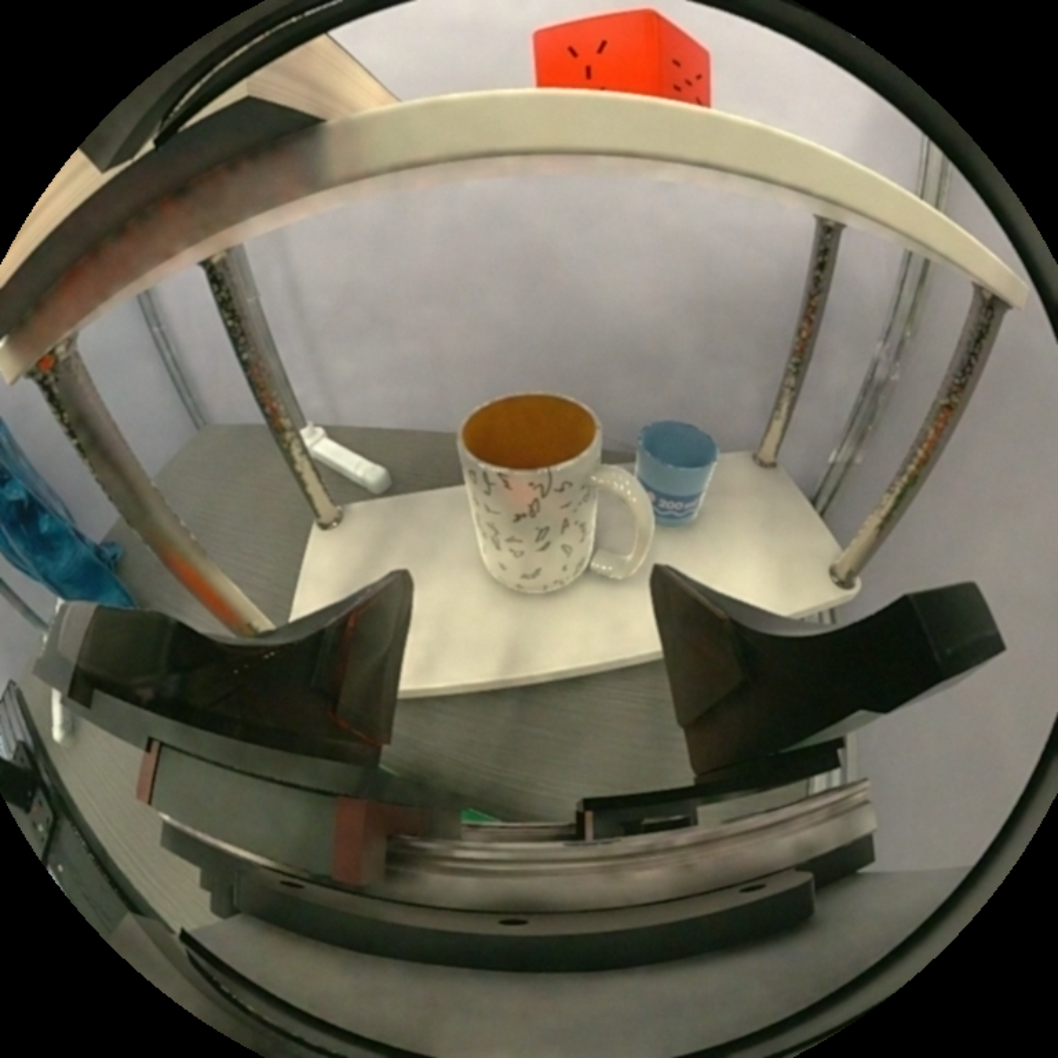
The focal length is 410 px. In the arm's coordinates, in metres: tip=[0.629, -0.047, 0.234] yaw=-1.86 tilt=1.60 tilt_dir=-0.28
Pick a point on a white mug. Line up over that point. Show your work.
White mug: pixel (533, 473)
Going straight down, the gripper lands at: (543, 721)
Offset right in the image ≈ 0.001 m
Offset up in the image ≈ 0.078 m
Image right, in the arm's axes = (cos(yaw), sin(yaw)) = (cos(-1.86), sin(-1.86)) = (-0.285, -0.958)
Image up, in the arm's axes = (-sin(yaw), cos(yaw)) = (0.958, -0.285)
Move = offset right * image right + offset up * image up = 0.001 * (-0.285, -0.958) + 0.078 * (0.958, -0.285) = (0.074, -0.023) m
Goal = tip + move = (0.629, -0.047) + (0.074, -0.023) = (0.703, -0.070) m
Distance to move = sqrt(0.074^2 + (-0.023)^2) = 0.077 m
Lined up already (within 0.02 m)? 0.077 >= 0.02, so no
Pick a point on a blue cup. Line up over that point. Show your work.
Blue cup: pixel (679, 453)
Going straight down, the gripper lands at: (543, 721)
Offset right in the image ≈ 0.130 m
Offset up in the image ≈ 0.197 m
Image right, in the arm's axes = (cos(yaw), sin(yaw)) = (cos(-1.86), sin(-1.86)) = (-0.285, -0.958)
Image up, in the arm's axes = (-sin(yaw), cos(yaw)) = (0.958, -0.285)
Move = offset right * image right + offset up * image up = 0.130 * (-0.285, -0.958) + 0.197 * (0.958, -0.285) = (0.152, -0.181) m
Goal = tip + move = (0.629, -0.047) + (0.152, -0.181) = (0.781, -0.228) m
Distance to move = sqrt(0.152^2 + (-0.181)^2) = 0.236 m
Lined up already (within 0.02 m)? 0.236 >= 0.02, so no
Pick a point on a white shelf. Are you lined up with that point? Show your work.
White shelf: pixel (774, 566)
Going straight down, the gripper lands at: (543, 721)
Offset right in the image ≈ 0.202 m
Offset up in the image ≈ 0.092 m
Image right, in the arm's axes = (cos(yaw), sin(yaw)) = (cos(-1.86), sin(-1.86)) = (-0.285, -0.958)
Image up, in the arm's axes = (-sin(yaw), cos(yaw)) = (0.958, -0.285)
Move = offset right * image right + offset up * image up = 0.202 * (-0.285, -0.958) + 0.092 * (0.958, -0.285) = (0.031, -0.220) m
Goal = tip + move = (0.629, -0.047) + (0.031, -0.220) = (0.660, -0.267) m
Distance to move = sqrt(0.031^2 + (-0.220)^2) = 0.222 m
Lined up (within 0.02 m)? 0.222 >= 0.02, so no
